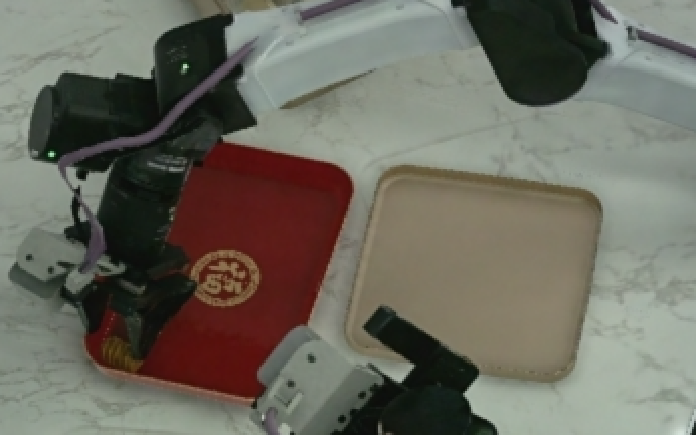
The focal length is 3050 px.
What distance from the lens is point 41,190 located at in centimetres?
251.6

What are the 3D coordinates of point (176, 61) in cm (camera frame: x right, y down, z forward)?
(-12.5, -11.3, 222.0)

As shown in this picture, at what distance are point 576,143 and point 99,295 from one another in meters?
0.428

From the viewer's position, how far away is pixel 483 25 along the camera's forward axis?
2.157 metres

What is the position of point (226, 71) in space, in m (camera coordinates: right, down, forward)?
(-0.087, -0.104, 2.187)

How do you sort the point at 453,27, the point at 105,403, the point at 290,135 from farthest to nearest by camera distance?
1. the point at 290,135
2. the point at 105,403
3. the point at 453,27

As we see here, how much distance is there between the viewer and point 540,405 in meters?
2.371

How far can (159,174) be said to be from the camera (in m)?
2.269

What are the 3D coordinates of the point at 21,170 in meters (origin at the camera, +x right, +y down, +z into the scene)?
(-0.271, -0.039, 2.529)

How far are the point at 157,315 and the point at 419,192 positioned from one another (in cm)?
27.3

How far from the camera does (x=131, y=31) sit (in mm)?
2617

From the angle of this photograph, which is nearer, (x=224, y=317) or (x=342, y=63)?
(x=342, y=63)

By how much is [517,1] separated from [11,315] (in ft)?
1.731

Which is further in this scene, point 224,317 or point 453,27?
point 224,317

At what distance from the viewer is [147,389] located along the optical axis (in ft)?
7.848

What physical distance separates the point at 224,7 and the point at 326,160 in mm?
157

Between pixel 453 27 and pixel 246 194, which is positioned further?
pixel 246 194

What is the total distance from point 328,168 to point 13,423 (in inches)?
13.34

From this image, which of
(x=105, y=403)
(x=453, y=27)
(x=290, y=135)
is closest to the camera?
(x=453, y=27)

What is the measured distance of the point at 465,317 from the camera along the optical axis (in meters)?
2.424

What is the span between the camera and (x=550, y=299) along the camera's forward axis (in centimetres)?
243.2

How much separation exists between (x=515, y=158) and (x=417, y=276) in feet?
0.477

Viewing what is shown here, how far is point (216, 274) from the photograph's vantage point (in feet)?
8.047
